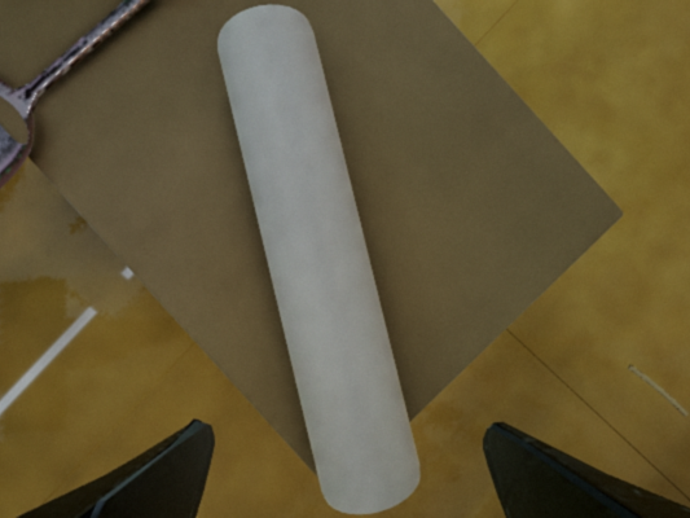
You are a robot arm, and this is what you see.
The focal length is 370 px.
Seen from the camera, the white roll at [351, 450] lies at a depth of 20 cm.
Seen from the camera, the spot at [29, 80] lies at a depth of 25 cm.
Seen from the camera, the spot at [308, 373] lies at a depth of 20 cm.
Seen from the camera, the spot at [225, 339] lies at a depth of 25 cm.
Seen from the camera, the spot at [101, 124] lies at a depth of 25 cm.
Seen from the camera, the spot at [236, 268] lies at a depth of 25 cm.
